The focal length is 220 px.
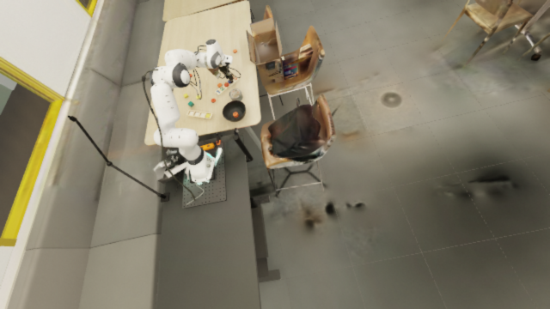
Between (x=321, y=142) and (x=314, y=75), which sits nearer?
(x=321, y=142)

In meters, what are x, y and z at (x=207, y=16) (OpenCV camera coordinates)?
(-0.680, -1.390, 2.224)

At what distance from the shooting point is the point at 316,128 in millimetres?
1534

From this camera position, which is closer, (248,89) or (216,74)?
(216,74)

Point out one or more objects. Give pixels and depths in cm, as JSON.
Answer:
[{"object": "black bowl", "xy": [241, 107], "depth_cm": 162.7}, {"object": "bag", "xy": [296, 137], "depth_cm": 153.9}, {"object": "carton", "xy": [270, 44], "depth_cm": 204.5}, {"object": "chair", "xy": [320, 112], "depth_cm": 160.1}]

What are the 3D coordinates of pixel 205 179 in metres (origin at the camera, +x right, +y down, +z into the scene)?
(-0.461, 0.169, 1.470)

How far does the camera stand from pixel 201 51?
200.7 centimetres

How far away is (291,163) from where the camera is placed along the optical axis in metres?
1.651

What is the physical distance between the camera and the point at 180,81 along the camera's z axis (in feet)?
3.629

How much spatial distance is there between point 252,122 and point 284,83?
25.43 inches

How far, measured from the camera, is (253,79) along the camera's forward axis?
1747 mm

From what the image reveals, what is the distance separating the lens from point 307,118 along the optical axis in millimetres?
1579

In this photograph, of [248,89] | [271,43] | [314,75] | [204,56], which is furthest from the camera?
[271,43]

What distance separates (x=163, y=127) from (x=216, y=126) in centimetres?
47.6

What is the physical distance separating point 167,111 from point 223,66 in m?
0.632

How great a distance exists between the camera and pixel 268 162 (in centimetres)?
169.9

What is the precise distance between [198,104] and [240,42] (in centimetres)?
70.6

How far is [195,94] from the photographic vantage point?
5.859ft
